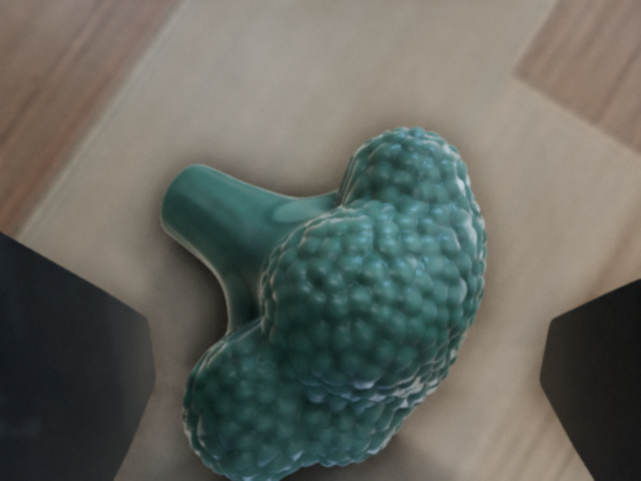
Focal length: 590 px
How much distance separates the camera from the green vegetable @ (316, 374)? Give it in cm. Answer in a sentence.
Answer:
The green vegetable @ (316, 374) has a depth from the camera of 7.1 cm.
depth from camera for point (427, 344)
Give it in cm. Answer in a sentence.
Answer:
From where the picture was taken, point (427, 344) is about 7.1 cm away.
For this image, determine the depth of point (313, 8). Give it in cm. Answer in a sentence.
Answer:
The z-distance from the camera to point (313, 8) is 11.0 cm.
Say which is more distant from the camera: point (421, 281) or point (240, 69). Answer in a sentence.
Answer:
Of the two, point (421, 281) and point (240, 69), the farther is point (240, 69).
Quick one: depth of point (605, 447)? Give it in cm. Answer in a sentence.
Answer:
In this image, the depth of point (605, 447) is roughly 7.1 cm.
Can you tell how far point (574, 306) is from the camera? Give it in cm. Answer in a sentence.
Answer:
From the lens, point (574, 306) is about 10.5 cm away.
